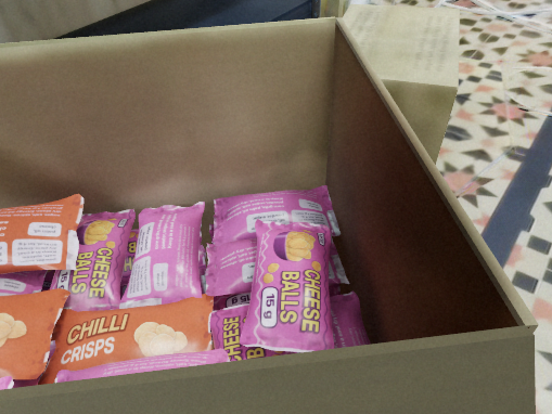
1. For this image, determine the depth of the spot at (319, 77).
0.398 m from the camera.
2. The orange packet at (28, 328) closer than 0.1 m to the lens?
no
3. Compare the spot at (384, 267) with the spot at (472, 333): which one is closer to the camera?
The spot at (472, 333).
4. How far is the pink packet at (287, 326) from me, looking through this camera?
Somewhere near 0.320 m.
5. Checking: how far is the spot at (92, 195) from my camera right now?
Roughly 0.463 m from the viewpoint.
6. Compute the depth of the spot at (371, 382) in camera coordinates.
Roughly 0.138 m.
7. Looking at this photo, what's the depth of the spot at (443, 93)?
Looks like 0.519 m.
